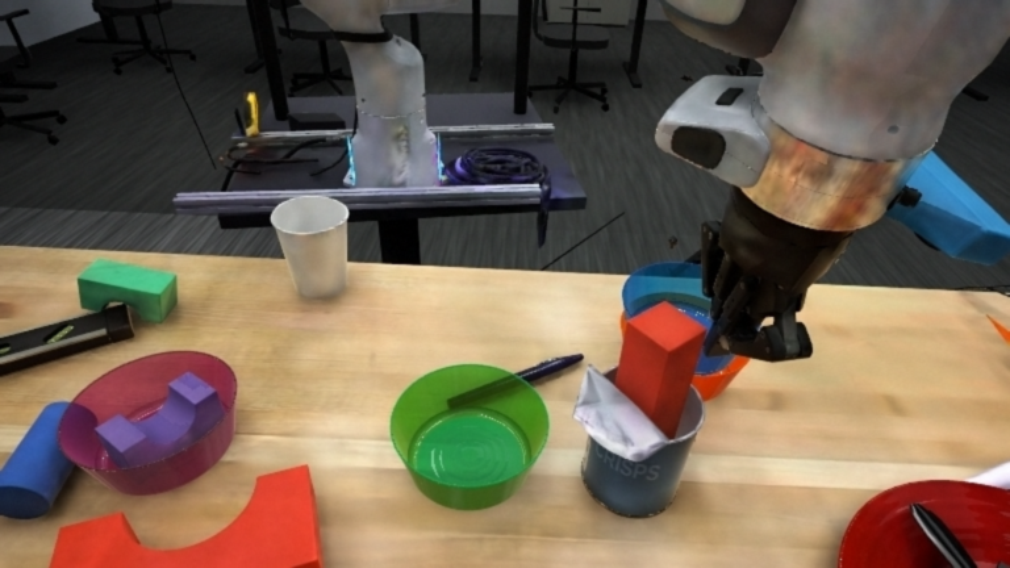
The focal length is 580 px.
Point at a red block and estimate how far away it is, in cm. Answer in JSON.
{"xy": [663, 345], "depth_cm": 35.0}
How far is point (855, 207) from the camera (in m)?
0.293
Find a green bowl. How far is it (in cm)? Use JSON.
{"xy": [458, 402], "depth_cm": 49.8}
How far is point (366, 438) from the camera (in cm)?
47.7
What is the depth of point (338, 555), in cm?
39.5
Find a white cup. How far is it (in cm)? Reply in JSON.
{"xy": [313, 259], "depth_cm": 58.9}
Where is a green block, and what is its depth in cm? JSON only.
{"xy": [105, 280], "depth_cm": 55.5}
